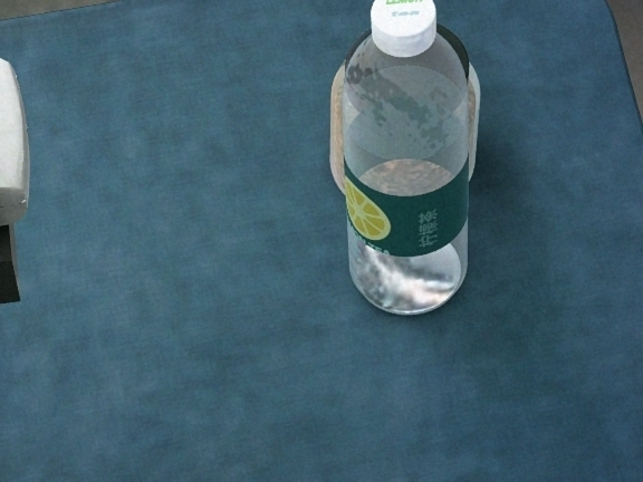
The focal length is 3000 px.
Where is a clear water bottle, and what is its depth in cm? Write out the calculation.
Pixel: (423, 266)
Opposite edges: (345, 173), (468, 173)
Size in pixels = 468 - 345 = 123 px
Real size ≈ 6.3 cm
Distance from the camera = focal length × real size / size in pixels = 3000 × 6.3 / 123 = 153.7 cm
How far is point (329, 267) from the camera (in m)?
1.619
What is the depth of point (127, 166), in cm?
166.9
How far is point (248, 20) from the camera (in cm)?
172.5
